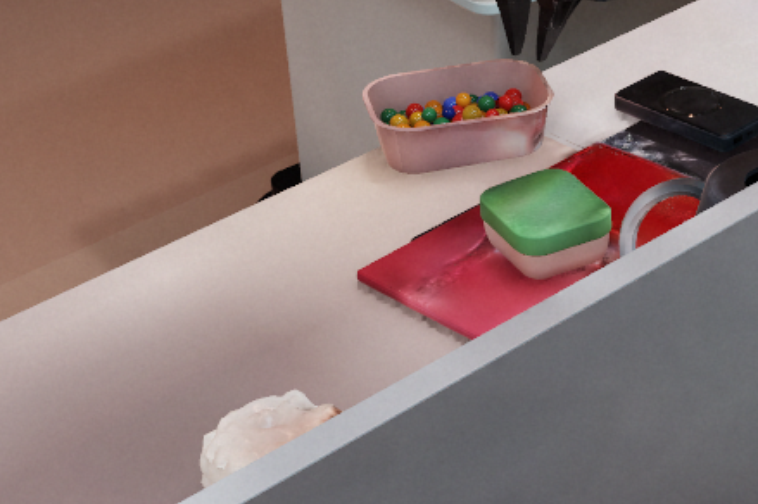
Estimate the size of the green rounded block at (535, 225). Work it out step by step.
Actual size ≈ 10.1 cm
Edges: (490, 241), (605, 203)
Apparent size = √((605 - 490)² + (241 - 203)²) = 121 px
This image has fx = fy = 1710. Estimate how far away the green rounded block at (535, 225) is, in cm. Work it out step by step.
Distance = focal length × actual size / apparent size = 1710 × 10.1 / 121 = 142.7 cm
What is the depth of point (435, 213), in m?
1.507
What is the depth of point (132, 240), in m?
2.966
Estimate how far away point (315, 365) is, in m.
1.325
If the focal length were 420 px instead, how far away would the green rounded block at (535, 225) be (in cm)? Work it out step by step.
Distance = focal length × actual size / apparent size = 420 × 10.1 / 121 = 35.1 cm
